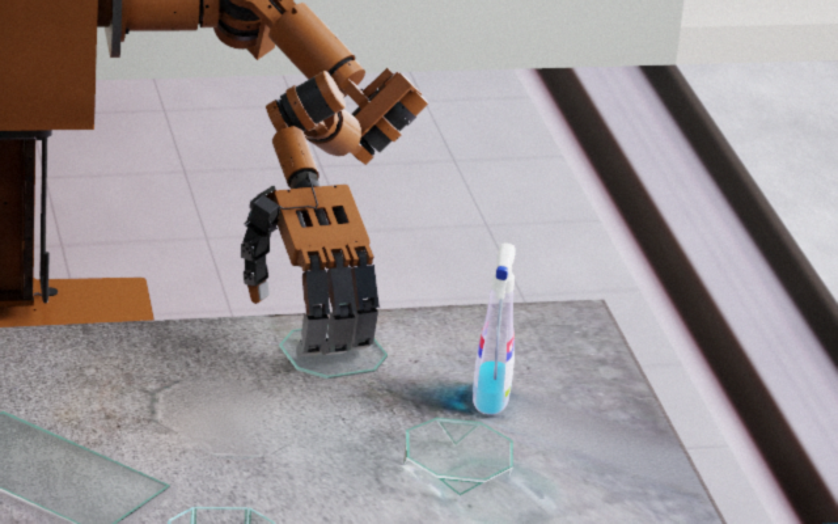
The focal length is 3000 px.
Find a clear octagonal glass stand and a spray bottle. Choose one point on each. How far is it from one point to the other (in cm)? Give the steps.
Clear octagonal glass stand: at (475, 446), depth: about 420.3 cm
Spray bottle: at (492, 337), depth: about 429.7 cm
Difference in the image plane: about 15.2 cm
Depth difference = 429.7 - 420.3 = 9.4 cm
Total distance = sqrt(difference in the image plane^2 + depth difference^2) = sqrt(15.2^2 + 9.4^2) = 17.9 cm
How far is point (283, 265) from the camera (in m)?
6.308
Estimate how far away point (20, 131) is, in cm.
495.3
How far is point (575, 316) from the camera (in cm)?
462.3
